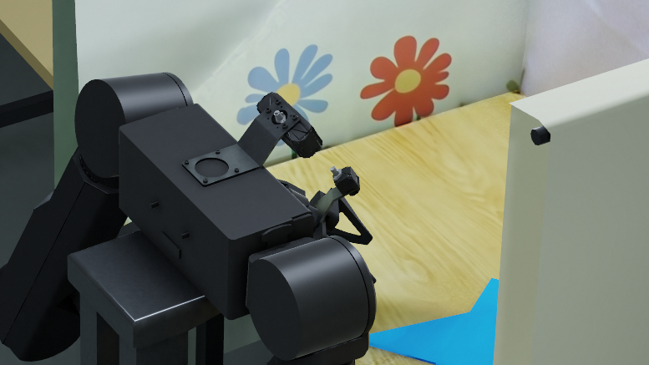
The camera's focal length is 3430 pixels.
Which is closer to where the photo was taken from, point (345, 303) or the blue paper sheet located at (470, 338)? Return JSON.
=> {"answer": "point (345, 303)"}
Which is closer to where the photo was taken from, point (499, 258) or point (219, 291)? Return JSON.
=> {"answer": "point (219, 291)"}
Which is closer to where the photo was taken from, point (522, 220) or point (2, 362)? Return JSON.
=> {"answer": "point (522, 220)"}
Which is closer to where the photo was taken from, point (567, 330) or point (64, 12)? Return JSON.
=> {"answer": "point (567, 330)"}
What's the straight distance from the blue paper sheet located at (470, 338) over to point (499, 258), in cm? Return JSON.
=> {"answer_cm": 19}
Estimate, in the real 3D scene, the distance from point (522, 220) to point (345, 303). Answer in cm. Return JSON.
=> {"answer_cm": 32}
